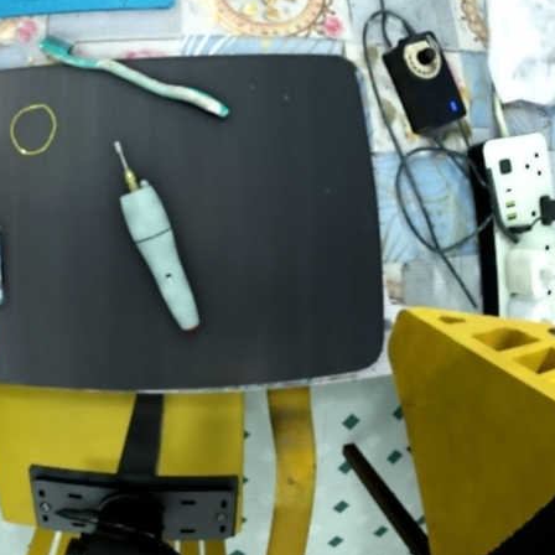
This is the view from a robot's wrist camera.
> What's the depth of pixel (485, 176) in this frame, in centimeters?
40.7 cm
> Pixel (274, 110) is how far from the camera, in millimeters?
377 mm
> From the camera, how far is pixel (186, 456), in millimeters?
729 mm
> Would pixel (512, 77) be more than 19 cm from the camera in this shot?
yes
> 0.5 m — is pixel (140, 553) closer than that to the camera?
yes
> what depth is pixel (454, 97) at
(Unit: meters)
0.378 m
